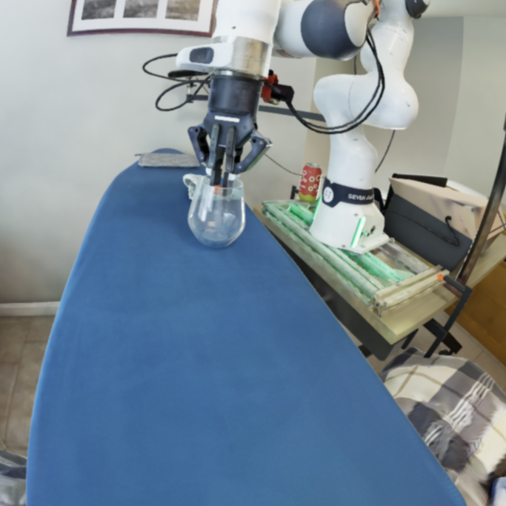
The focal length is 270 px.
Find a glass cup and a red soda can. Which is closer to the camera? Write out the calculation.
Glass cup: pixel (219, 204), depth ≈ 38.8 cm
Red soda can: pixel (307, 185), depth ≈ 82.4 cm
Comparison: 38.8 < 82.4
Answer: glass cup
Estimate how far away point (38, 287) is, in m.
1.178
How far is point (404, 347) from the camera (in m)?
0.580
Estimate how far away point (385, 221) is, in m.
0.772
